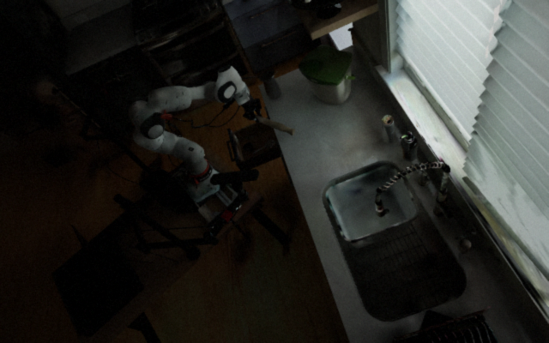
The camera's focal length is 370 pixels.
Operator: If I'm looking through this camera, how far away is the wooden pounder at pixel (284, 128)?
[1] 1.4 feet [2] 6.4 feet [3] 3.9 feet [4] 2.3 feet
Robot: [2]
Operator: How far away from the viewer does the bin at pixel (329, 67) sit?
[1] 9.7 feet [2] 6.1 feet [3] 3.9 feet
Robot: [2]
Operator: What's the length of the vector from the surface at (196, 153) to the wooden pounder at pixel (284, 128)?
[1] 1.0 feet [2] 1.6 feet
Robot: [2]
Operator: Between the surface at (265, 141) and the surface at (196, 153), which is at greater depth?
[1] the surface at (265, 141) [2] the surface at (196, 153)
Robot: [1]
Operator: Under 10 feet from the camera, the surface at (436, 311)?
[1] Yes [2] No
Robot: [1]
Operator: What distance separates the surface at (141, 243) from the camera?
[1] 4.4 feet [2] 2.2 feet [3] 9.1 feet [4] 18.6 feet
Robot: [1]
